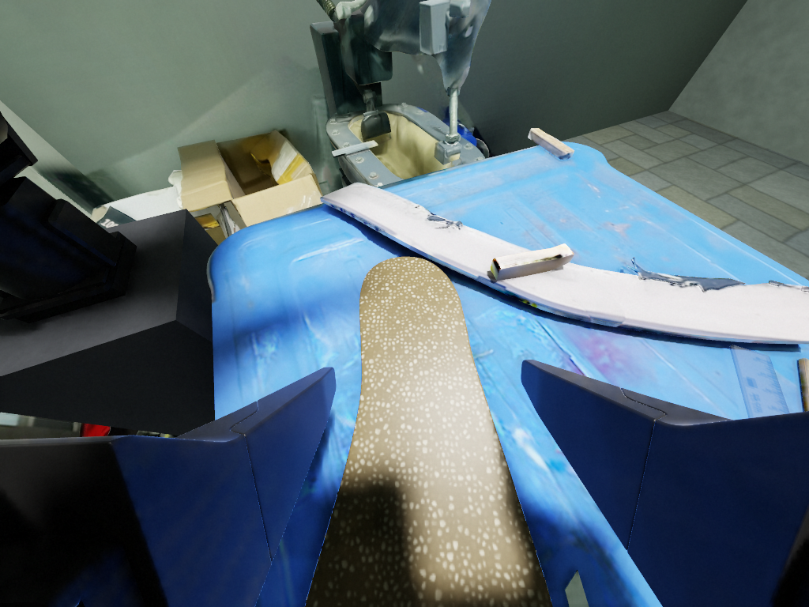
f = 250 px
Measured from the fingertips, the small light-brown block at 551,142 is 308 mm away.
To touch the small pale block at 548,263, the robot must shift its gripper 88 mm right, 42 mm up and 75 mm forward.
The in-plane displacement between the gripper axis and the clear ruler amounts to 183 mm right and 30 mm down.
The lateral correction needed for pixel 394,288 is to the left.
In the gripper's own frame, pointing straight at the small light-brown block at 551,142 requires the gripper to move up.
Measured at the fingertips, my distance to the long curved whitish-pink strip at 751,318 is 210 mm.
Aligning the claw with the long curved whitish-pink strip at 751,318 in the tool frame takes 204 mm right and 10 mm up.
